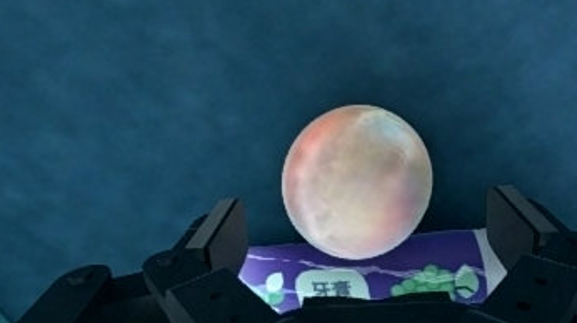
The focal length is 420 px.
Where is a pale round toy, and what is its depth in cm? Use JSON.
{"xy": [379, 180], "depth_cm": 14.7}
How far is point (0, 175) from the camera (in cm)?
21.2
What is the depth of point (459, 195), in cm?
21.4
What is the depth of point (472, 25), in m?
0.190
